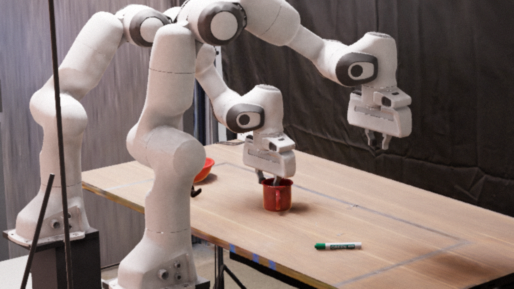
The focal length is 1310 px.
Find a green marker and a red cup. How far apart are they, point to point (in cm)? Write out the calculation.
Green marker: pixel (338, 245), depth ≈ 344.5 cm
Red cup: pixel (275, 194), depth ≈ 374.2 cm
Difference across the image ≈ 20.4 cm
Depth difference = 374.2 − 344.5 = 29.7 cm
Distance = √(difference across the image² + depth difference²) = √(20.4² + 29.7²) = 36.0 cm
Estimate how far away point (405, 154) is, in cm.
400.1
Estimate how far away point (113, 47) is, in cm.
349.9
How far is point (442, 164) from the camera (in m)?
3.899
